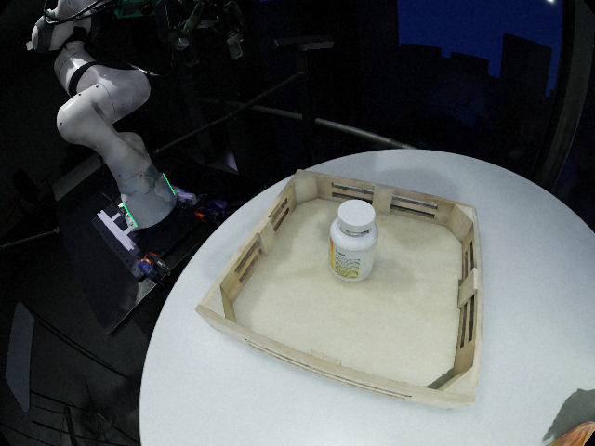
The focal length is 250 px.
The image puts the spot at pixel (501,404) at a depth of 6.4 inches.
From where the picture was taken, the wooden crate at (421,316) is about 10.4 inches away.
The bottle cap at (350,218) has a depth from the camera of 10.0 inches.
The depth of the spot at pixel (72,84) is 14.0 inches.
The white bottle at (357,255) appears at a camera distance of 10.6 inches.
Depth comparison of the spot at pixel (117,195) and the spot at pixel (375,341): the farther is the spot at pixel (117,195).
